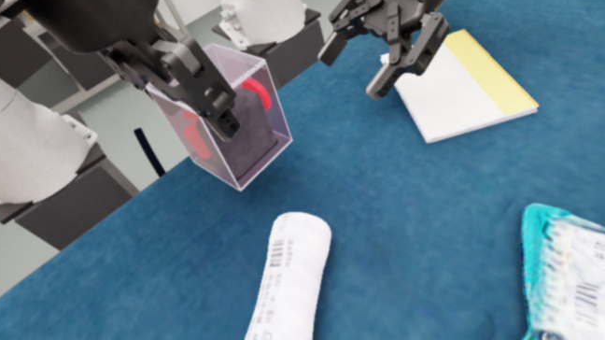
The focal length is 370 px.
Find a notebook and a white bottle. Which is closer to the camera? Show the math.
Notebook: at (455, 85), depth ~ 53.4 cm
White bottle: at (274, 311), depth ~ 31.7 cm
Depths: 31.7 < 53.4
Closer: white bottle
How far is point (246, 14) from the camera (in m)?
0.717
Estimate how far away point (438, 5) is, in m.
0.390
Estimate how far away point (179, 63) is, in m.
0.237
